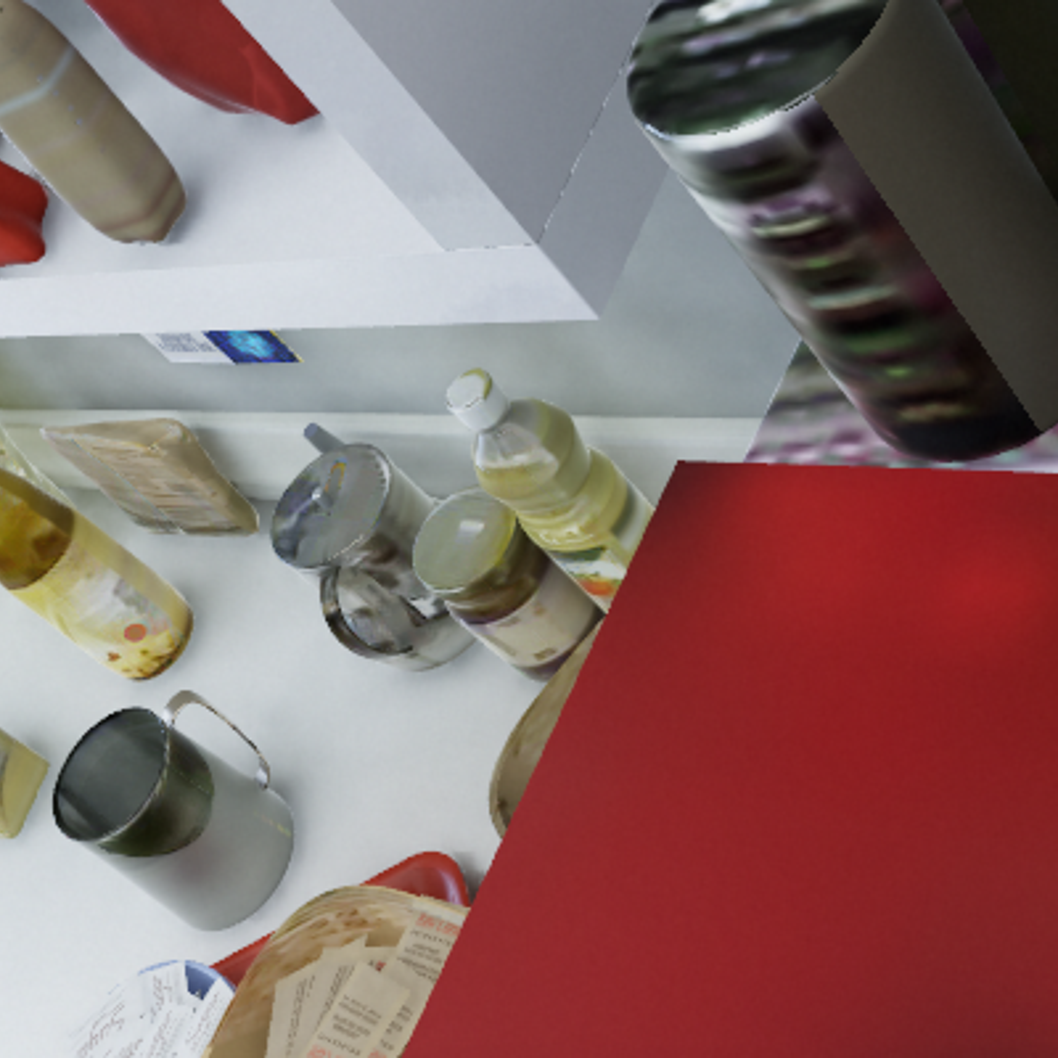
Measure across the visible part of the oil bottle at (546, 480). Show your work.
True size ≈ 5.4 cm
Edges: (515, 511), (584, 443)
Size in the image = √((584 - 515)² + (511 - 443)²) = 97 px
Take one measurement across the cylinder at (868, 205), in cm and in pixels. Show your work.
True size ≈ 6.3 cm
Edges: (762, 287), (998, 106)
Size in the image = √((998 - 762)² + (287 - 106)²) = 297 px
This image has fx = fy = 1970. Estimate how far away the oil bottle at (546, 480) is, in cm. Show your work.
Distance = focal length × true size / size in the image = 1970 × 5.4 / 97 = 109.7 cm
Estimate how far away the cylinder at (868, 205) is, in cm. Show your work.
Distance = focal length × true size / size in the image = 1970 × 6.3 / 297 = 41.8 cm
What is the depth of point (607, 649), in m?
0.447
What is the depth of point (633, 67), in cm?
42.9
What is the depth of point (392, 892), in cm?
104.7
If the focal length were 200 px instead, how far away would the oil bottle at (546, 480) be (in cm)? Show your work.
Distance = focal length × true size / size in the image = 200 × 5.4 / 97 = 11.1 cm
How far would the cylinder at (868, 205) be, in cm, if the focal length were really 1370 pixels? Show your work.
Distance = focal length × true size / size in the image = 1370 × 6.3 / 297 = 29.1 cm
